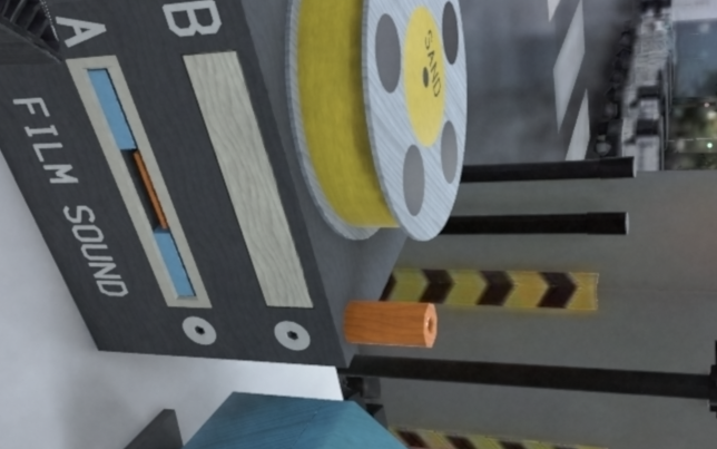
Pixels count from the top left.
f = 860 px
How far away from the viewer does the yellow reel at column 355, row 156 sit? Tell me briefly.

The camera is separated from the yellow reel at column 355, row 156 by 0.398 metres.

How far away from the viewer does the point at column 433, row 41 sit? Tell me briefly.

The camera is separated from the point at column 433, row 41 by 0.465 metres.

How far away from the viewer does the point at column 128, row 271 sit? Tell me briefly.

The camera is separated from the point at column 128, row 271 by 0.467 metres.

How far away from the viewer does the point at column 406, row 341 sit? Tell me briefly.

The camera is separated from the point at column 406, row 341 by 0.442 metres.

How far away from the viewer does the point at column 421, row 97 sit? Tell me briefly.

The camera is separated from the point at column 421, row 97 by 0.444 metres.

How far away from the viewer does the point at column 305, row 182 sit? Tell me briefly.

The camera is separated from the point at column 305, row 182 by 0.407 metres.

